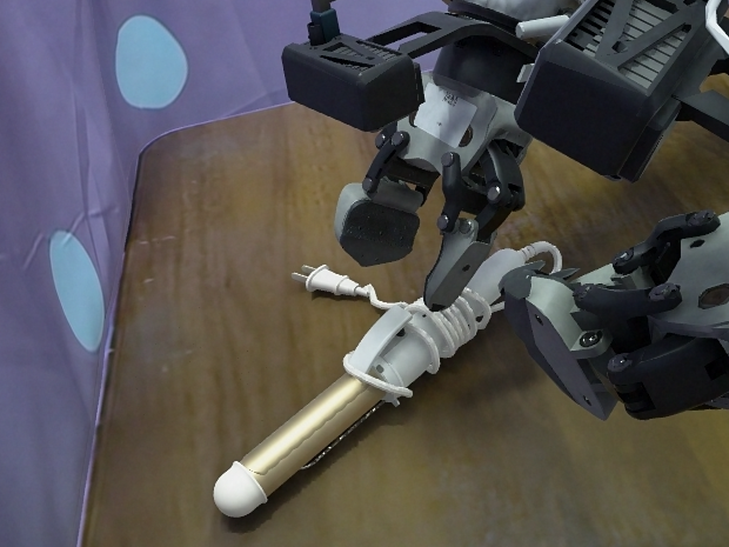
Query: Find the distance between pixel (93, 451) and the camera. In mm, please. Digits only.
Result: 575
Query: Find the distance between pixel (674, 68) and the camera. In mm, please. Digits only.
Result: 234
Query: Find the distance between pixel (516, 77) and the camera. In mm, please. Digits only.
Result: 480
Query: Find the distance between pixel (602, 142) and the camera. In mm, please. Digits only.
Result: 237
